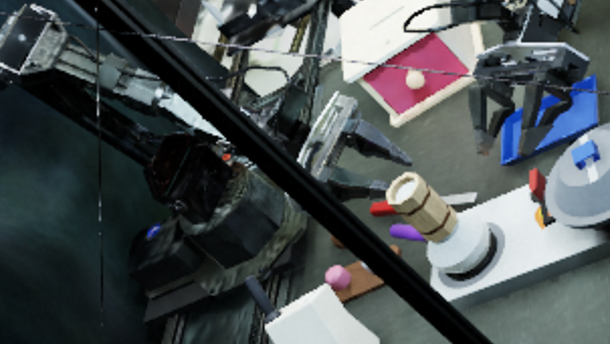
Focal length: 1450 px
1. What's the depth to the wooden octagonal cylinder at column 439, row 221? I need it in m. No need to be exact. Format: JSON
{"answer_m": 1.6}
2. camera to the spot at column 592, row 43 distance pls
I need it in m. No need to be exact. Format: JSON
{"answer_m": 1.8}
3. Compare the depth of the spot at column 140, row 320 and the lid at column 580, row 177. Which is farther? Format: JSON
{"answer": "spot at column 140, row 320"}
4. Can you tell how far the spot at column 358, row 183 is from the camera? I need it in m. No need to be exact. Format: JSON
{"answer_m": 1.7}
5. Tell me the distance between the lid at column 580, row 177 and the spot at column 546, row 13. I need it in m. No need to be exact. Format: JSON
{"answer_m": 0.2}
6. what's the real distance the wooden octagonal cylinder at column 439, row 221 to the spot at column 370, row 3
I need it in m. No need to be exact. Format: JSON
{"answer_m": 0.5}
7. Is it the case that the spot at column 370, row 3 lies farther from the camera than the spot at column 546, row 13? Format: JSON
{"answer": true}
